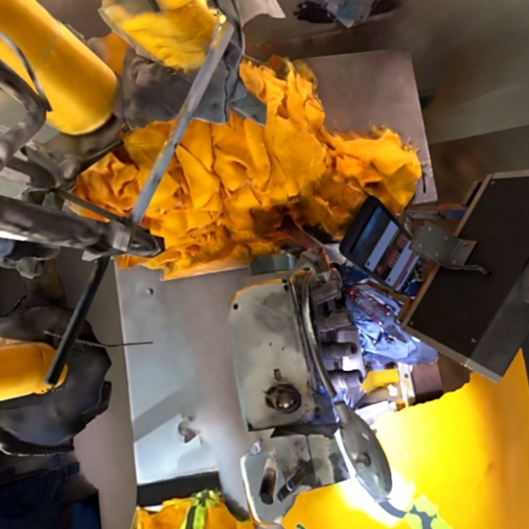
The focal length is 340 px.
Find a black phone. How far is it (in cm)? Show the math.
Location: (390, 254)
Endpoints: (363, 271), (400, 222)
Span in the image = √((400 - 363)² + (271 - 222)²) = 61 px
Physical span ≈ 8.1 cm
Depth = focal length · physical span / span in the image = 340 · 8.1 / 61 = 45.1 cm
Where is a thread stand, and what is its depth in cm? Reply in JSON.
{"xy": [12, 160], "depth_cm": 36.0}
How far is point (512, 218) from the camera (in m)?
0.262
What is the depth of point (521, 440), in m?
0.542
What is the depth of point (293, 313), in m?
0.366
